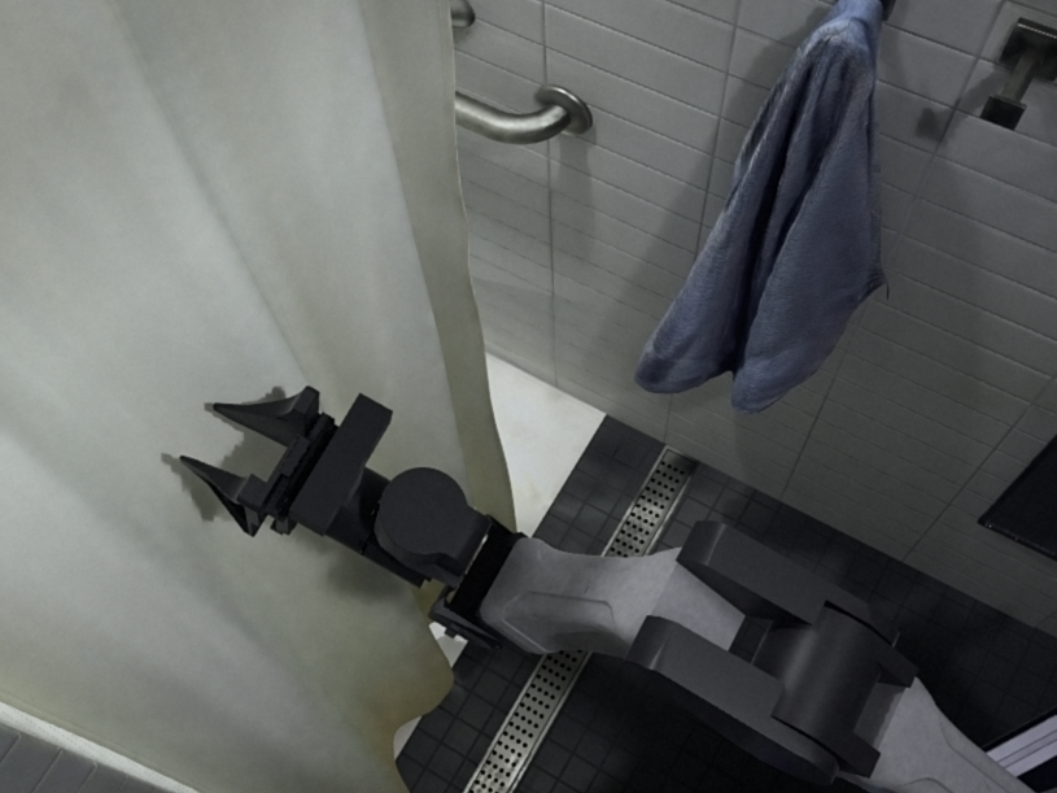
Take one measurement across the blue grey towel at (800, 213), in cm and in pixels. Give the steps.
Real size: about 18.4 cm
Edges: (731, 180), (880, 252)
Apparent size = sqrt((880 - 731)^2 + (252 - 180)^2) = 165 px
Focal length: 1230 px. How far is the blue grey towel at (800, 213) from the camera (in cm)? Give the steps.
Depth = focal length * real size / apparent size = 1230 * 18.4 / 165 = 137.2 cm
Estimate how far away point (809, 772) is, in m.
0.648
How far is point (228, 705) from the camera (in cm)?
116.0
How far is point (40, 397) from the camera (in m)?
0.838
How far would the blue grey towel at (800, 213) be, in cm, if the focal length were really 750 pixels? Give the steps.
Depth = focal length * real size / apparent size = 750 * 18.4 / 165 = 83.6 cm
